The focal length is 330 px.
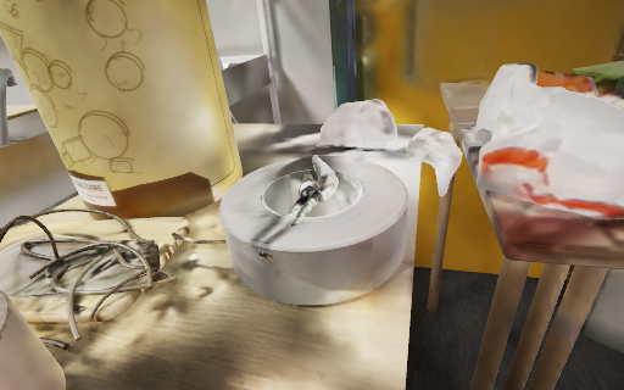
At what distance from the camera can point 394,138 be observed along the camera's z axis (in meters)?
0.44

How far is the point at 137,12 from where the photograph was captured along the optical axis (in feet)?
0.84

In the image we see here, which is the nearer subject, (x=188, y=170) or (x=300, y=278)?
(x=300, y=278)

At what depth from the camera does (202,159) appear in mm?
333

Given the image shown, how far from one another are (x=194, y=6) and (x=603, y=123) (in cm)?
42.4

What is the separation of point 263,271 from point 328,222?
0.171 ft

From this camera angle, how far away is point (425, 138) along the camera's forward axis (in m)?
0.40

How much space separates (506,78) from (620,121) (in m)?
0.22

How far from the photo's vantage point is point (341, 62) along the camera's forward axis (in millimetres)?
1086

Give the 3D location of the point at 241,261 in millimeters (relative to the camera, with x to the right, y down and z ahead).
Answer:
(-48, 45, 226)

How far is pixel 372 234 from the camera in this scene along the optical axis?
203 mm

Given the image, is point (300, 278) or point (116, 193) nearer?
point (300, 278)

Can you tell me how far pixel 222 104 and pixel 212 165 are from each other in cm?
6.6

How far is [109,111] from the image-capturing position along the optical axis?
0.907 feet

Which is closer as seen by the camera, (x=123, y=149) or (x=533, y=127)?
(x=123, y=149)

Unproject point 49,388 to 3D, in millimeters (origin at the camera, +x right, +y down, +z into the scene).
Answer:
(-110, 81, 140)

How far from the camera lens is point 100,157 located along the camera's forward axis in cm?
29.5
